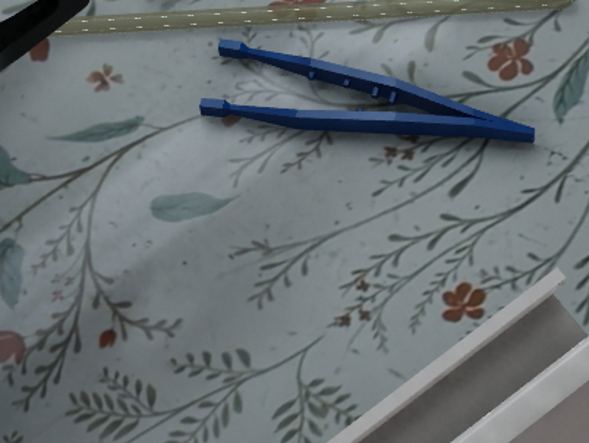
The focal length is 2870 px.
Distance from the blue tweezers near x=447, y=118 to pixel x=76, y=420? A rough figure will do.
Approximately 6 in

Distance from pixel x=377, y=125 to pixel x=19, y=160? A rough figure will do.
Approximately 5 in

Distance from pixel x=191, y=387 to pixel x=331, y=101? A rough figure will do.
Approximately 4 in

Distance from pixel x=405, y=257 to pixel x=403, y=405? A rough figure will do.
Approximately 8 in

